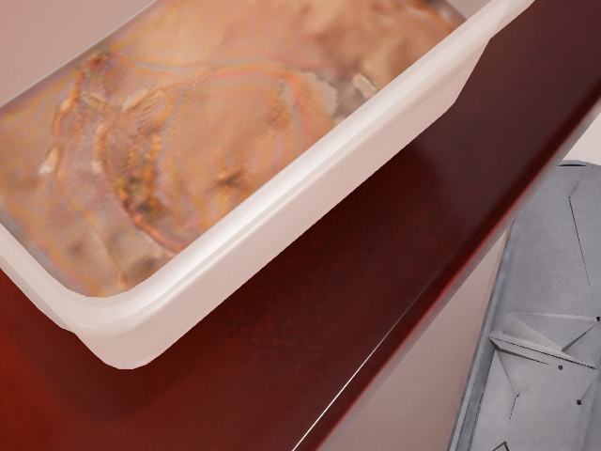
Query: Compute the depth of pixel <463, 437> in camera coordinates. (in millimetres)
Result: ~884 mm
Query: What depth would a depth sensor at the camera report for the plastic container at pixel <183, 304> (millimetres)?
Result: ~338 mm
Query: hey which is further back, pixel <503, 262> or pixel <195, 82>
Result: Pixel <503, 262>
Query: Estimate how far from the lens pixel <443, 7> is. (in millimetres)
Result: ~394 mm
